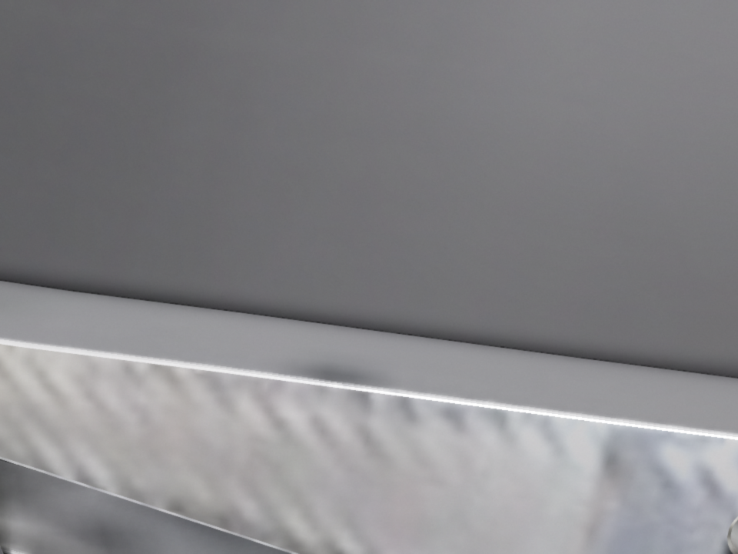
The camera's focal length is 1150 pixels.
Estimate the distance from the camera to point [437, 366]. A rough figure will do. Write numbers in words.
thirteen centimetres
What is the true 3D distance from point [284, 217] to point [407, 548]? A rough figure will do. Write numbers in words.
four centimetres
How far away from the viewer does point [247, 275] sit? A rough figure will do. Write numbers in words.
fourteen centimetres
